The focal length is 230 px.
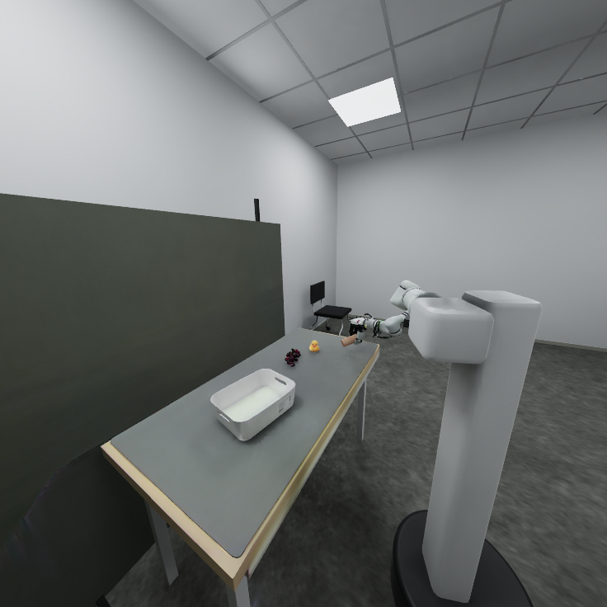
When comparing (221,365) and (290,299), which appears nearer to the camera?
(221,365)

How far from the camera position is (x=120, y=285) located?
86.9 centimetres

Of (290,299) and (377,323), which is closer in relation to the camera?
(377,323)

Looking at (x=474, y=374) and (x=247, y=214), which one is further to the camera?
(x=247, y=214)

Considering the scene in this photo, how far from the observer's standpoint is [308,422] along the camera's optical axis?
0.84 m

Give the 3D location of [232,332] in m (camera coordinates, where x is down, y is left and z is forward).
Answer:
(0.187, 0.455, 1.427)

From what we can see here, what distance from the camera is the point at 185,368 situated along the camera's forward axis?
3.793 ft

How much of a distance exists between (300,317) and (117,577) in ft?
8.63

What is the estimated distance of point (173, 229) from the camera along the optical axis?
40.38 inches

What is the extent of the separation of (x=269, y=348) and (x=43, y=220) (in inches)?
43.43

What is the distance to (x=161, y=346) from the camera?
103.5cm

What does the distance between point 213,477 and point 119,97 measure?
1.87 m

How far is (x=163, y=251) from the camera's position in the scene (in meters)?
1.00

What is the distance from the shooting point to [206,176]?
1.71 metres

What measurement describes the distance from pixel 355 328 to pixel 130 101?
1.82m

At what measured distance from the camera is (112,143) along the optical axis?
1.19 m

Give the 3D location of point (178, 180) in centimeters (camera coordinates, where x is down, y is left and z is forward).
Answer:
(-84.7, 86.6, 152.5)
